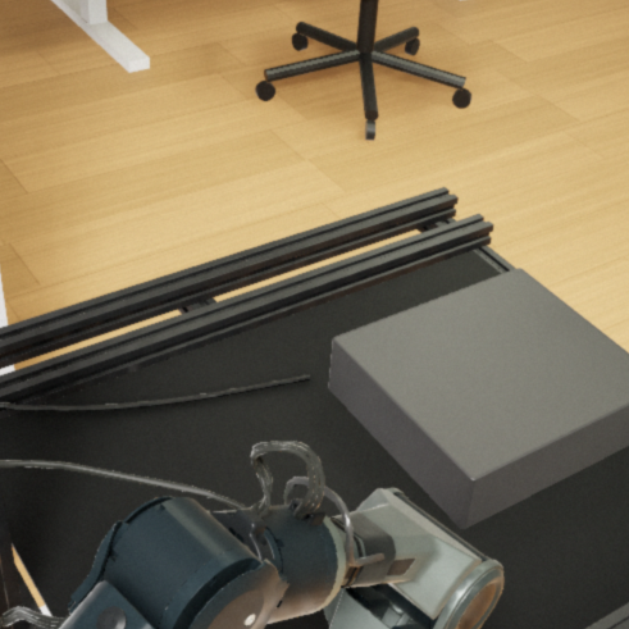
<question>how far is the spot at pixel x=119, y=442 from the spot at pixel x=434, y=429 in real life
Answer in a sentence.</question>
<answer>A string stretched from the spot at pixel x=434, y=429 to the spot at pixel x=119, y=442 would measure 312 mm.</answer>
<question>how far is the spot at pixel x=428, y=493 from the spot at pixel x=297, y=263 in real life
Answer in a sentence.</question>
<answer>A string stretched from the spot at pixel x=297, y=263 to the spot at pixel x=428, y=493 would measure 390 mm.</answer>
<question>how far is the spot at pixel x=450, y=460 from the spot at pixel x=212, y=496 in real life
Answer in a sentence.</question>
<answer>A string stretched from the spot at pixel x=212, y=496 to the spot at pixel x=450, y=460 would measure 439 mm.</answer>
<question>How far is the spot at pixel x=164, y=583 from where the picture was taken? Answer in a sentence.</question>
<answer>The range from the camera to the spot at pixel x=164, y=583 is 474 mm.</answer>
